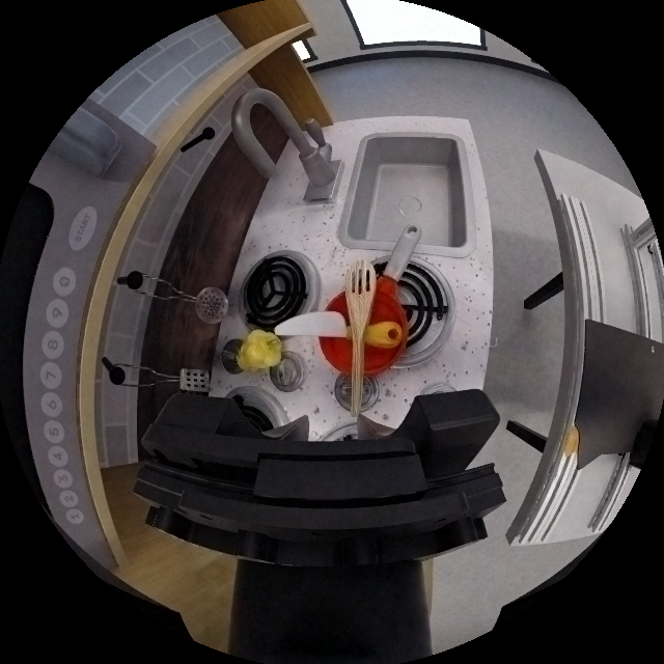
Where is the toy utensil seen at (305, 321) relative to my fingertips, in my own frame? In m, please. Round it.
0.03 m to the left, 0.02 m up, 0.11 m forward
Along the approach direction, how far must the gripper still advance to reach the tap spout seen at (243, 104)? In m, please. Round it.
0.12 m
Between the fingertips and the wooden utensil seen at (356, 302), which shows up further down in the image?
the fingertips
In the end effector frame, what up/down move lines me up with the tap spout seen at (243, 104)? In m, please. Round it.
0.25 m up
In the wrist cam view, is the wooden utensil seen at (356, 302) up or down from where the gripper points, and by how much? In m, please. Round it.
0.04 m up
